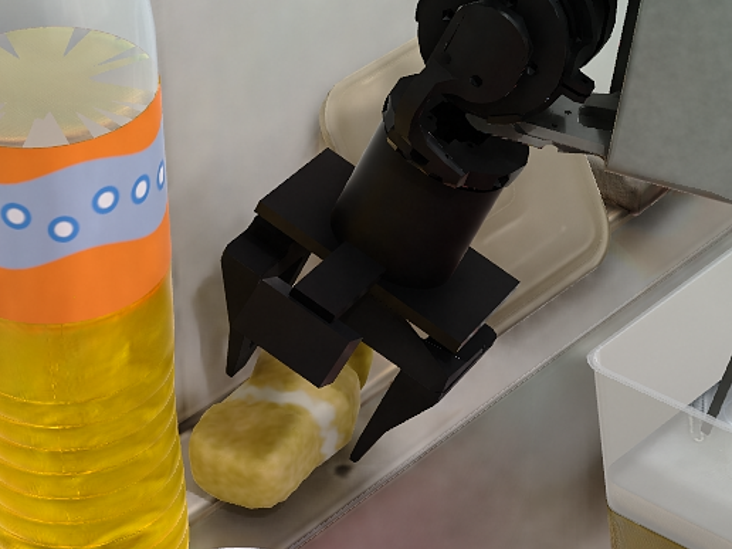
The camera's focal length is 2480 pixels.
[request] Depth reading at the spot at 534,23? Reply in plain English.
[reply] Estimated at 0.935 metres.
[request] Depth reading at the spot at 413,491? Reply in plain English.
[reply] Estimated at 1.111 metres.
[request] Depth reading at the spot at 283,461? Reply in plain English.
[reply] Estimated at 1.045 metres.
